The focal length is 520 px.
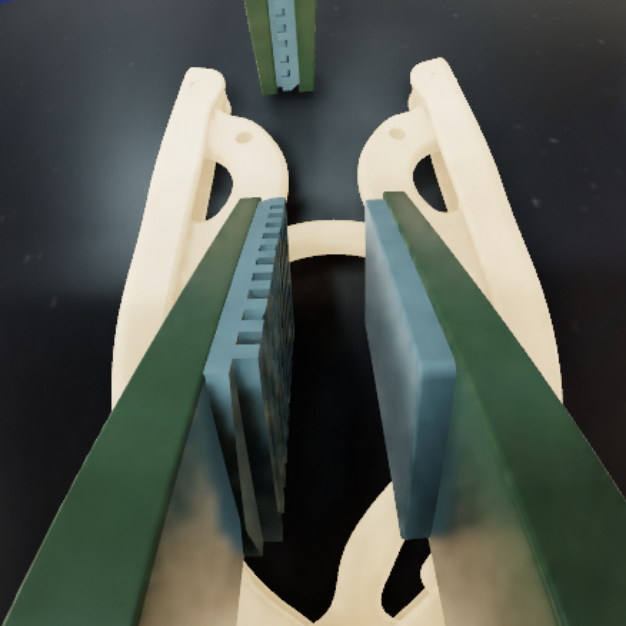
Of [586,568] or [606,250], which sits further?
[606,250]

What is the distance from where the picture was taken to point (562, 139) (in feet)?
0.372

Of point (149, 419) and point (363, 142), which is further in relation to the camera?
point (363, 142)

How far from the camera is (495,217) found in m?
0.088

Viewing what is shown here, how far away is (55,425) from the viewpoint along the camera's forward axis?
3.28 inches

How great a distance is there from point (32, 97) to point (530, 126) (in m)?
0.143

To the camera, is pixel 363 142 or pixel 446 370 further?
pixel 363 142

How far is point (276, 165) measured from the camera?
9.9 cm

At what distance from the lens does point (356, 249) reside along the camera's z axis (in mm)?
91

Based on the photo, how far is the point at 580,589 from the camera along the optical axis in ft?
0.066

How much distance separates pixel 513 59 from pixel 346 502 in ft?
0.420

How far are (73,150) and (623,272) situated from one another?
13.3 cm

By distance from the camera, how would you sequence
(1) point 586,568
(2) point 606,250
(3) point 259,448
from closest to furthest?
(1) point 586,568
(3) point 259,448
(2) point 606,250

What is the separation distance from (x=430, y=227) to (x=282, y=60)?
65mm

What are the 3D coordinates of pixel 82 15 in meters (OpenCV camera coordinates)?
(-0.086, -0.108, 0.154)

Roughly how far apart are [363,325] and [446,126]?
0.046 meters

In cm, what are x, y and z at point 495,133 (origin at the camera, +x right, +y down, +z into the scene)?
(4.4, -4.3, 11.4)

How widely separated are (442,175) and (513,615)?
0.094 metres

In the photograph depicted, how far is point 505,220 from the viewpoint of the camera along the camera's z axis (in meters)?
0.088

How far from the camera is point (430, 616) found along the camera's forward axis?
2.30 inches

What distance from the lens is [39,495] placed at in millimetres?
77

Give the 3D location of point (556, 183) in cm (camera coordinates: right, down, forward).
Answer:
(5.6, -2.9, 10.6)

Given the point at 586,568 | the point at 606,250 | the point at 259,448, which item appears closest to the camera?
the point at 586,568
